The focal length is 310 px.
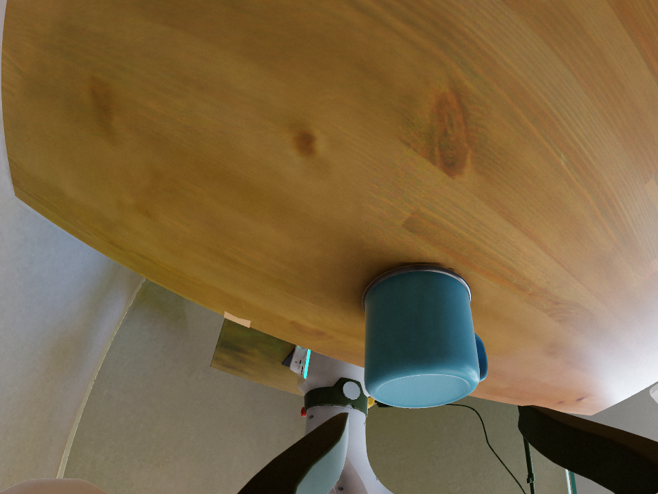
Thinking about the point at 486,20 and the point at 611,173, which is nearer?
the point at 486,20

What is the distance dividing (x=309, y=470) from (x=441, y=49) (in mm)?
173

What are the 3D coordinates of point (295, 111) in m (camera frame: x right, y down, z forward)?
(-0.019, -0.071, 0.153)

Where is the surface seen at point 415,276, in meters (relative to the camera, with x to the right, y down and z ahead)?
(0.060, 0.021, 0.210)

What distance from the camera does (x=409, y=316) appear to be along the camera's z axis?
0.189m

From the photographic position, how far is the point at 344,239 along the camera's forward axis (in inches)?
8.26

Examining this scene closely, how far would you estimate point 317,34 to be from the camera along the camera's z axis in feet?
0.406

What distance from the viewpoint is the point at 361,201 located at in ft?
0.614

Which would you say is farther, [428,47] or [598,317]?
[598,317]

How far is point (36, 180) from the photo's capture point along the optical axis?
20.9cm

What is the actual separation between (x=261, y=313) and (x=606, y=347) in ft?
1.421

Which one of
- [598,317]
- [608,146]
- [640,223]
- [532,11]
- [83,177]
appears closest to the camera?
[532,11]

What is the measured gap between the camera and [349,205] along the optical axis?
0.624 ft

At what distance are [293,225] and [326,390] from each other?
0.399 meters

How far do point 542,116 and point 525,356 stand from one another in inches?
11.28

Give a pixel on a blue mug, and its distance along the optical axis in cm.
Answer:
(412,308), 19.3 cm

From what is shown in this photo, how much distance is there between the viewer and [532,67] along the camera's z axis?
113 mm

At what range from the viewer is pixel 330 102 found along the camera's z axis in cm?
14.8
